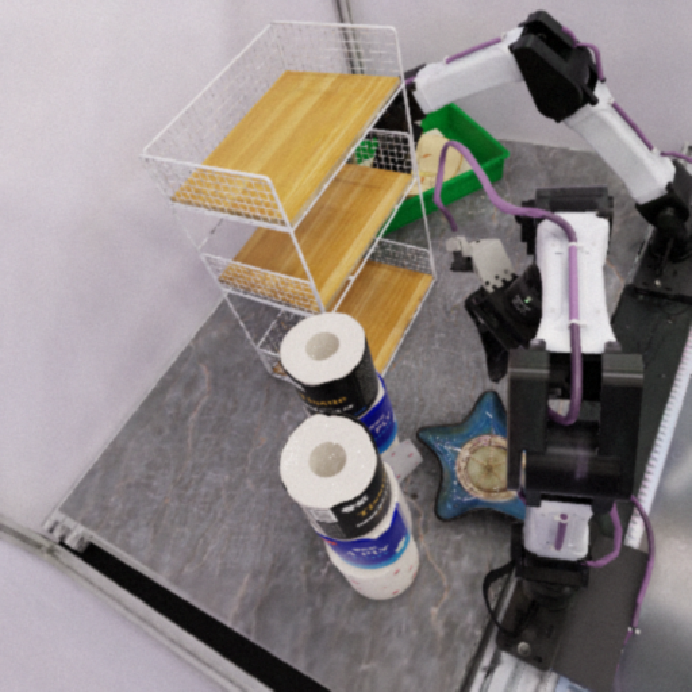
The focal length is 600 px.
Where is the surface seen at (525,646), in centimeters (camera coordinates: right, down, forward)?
(21.7, 36.4, 72.9)

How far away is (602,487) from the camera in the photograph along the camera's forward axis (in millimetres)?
451

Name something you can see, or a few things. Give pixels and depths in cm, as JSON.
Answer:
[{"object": "white wire shelf", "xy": [398, 52], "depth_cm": 78.6}, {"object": "blue wrapped paper roll", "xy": [396, 521], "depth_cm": 66.9}, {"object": "dark wrapped paper roll", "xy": [358, 492], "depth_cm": 57.4}, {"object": "wooden shelf", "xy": [270, 143], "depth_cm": 79.0}]

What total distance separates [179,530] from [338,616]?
29.6 cm

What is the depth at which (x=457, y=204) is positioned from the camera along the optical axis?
1244mm

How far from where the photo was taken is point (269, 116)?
0.831 m

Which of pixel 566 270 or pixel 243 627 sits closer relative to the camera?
pixel 566 270

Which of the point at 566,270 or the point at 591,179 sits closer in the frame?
the point at 566,270

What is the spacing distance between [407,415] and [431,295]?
0.835 ft

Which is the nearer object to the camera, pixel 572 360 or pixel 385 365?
pixel 572 360

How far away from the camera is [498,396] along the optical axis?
0.924 meters

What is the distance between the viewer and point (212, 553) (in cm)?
92.3

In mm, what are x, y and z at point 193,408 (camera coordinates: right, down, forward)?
(-275, 114, 1090)

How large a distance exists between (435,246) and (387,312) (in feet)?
0.626

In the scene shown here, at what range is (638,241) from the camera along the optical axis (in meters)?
1.087

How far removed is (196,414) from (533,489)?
29.00 inches

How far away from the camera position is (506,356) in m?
0.744

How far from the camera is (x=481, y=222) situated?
3.936 feet
